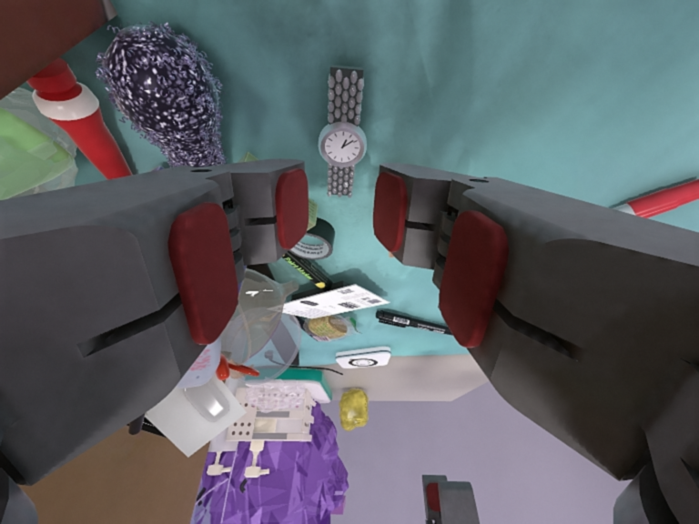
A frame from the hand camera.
real distance the white printed card @ (343,295) to the red tube @ (68,101) = 21.6 cm
the black marker @ (420,323) distance from lens = 36.0 cm
the white printed card @ (343,295) or the silver wristwatch @ (340,135) in front = The silver wristwatch
measured depth of the red tube @ (68,101) = 12.5 cm
Euclidean the silver wristwatch @ (340,135)–point (97,13) = 10.4 cm
distance from camera to point (662,408) = 3.8 cm
